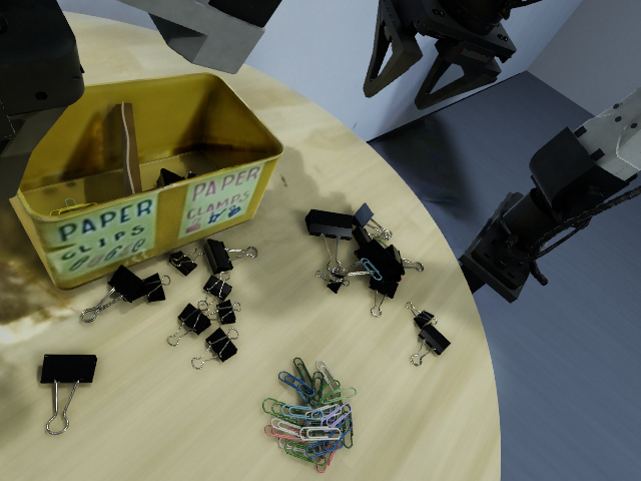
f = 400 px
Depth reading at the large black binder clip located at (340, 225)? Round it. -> 0.45 m
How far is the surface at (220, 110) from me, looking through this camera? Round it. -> 0.41 m
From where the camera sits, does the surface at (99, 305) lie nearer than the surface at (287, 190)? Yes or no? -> yes
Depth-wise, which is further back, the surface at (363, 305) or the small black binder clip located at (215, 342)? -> the surface at (363, 305)
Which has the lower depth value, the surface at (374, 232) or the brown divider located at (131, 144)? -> the brown divider located at (131, 144)
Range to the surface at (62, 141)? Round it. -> 0.34 m
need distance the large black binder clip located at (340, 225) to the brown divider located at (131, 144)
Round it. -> 0.23 m
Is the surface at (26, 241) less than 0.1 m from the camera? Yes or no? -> no
